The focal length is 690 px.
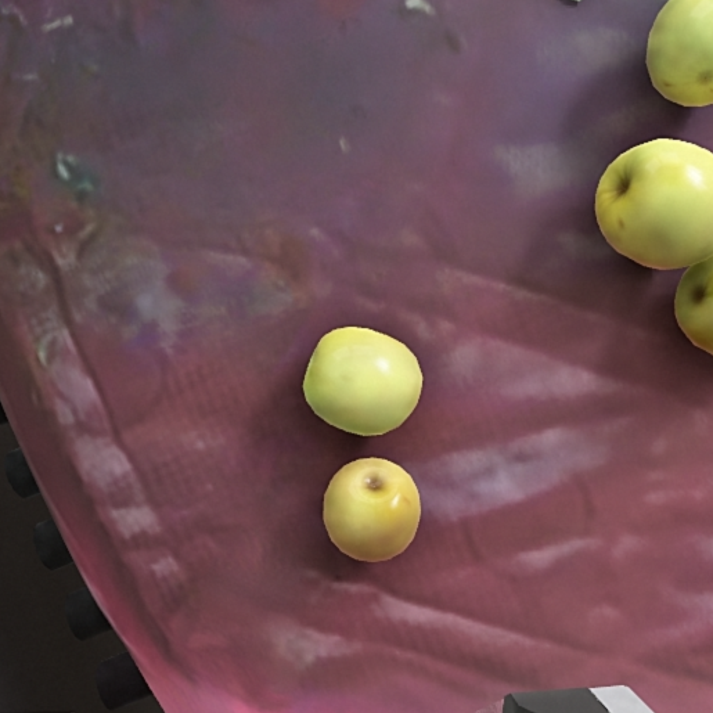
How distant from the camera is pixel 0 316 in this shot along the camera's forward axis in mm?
218

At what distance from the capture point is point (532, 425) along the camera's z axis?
21.9cm

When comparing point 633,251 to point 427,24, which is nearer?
point 633,251

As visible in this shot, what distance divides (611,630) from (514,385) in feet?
0.27

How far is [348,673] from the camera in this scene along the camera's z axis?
0.21 meters

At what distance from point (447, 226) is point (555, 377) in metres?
0.06

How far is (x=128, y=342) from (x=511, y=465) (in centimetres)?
12.6

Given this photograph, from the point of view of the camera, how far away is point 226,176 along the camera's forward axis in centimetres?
21.6

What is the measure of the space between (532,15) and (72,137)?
148mm

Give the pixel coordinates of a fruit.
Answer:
(349, 392)

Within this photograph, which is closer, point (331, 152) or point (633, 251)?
point (633, 251)

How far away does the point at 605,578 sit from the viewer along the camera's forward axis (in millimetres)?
218

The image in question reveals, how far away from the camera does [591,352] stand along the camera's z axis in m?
0.22

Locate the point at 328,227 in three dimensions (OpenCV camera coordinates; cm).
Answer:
(-0.9, -4.0, 21.7)

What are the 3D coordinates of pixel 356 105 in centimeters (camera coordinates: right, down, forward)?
(0.0, -7.8, 21.8)

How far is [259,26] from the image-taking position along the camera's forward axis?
216 mm

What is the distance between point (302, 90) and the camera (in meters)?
0.22
